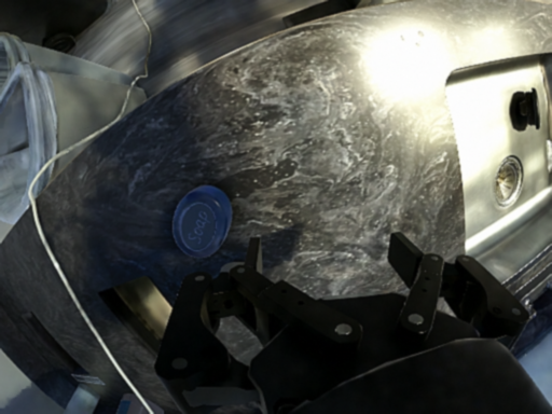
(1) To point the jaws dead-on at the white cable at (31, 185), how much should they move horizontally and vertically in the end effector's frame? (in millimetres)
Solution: The alignment correction needed for the white cable at (31, 185) in the gripper's own frame is 403 millimetres to the left and 30 millimetres up.
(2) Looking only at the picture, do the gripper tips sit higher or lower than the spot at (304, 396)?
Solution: In the picture, the gripper tips appear higher than the spot at (304, 396).
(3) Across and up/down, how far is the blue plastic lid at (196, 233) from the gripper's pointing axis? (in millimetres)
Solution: The gripper should go 112 millimetres to the left and 23 millimetres down.
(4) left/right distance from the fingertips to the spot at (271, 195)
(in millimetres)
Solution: About 38 millimetres to the left.
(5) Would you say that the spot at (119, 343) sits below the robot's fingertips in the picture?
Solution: Yes.
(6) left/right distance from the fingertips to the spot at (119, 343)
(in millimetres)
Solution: About 331 millimetres to the left.
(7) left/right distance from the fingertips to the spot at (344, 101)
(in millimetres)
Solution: About 31 millimetres to the right.
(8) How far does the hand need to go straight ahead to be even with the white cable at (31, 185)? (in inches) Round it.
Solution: Roughly 4 inches ahead of the tips.
